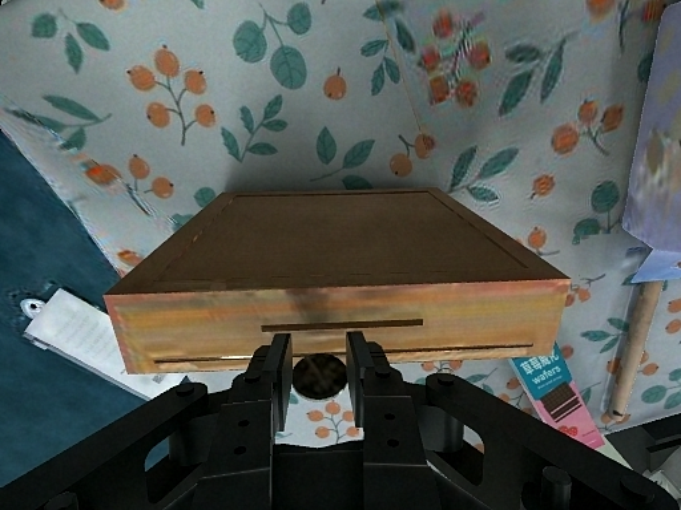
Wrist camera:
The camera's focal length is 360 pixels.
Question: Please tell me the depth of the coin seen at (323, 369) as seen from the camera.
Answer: 16.1 centimetres

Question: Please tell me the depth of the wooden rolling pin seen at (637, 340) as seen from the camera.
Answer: 44.1 centimetres

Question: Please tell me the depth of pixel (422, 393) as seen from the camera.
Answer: 11.1 centimetres

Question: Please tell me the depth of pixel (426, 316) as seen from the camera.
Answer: 17.6 centimetres

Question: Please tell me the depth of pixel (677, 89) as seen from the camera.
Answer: 30.9 centimetres

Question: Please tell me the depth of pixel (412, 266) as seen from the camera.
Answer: 19.4 centimetres

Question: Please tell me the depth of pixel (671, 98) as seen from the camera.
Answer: 31.7 centimetres

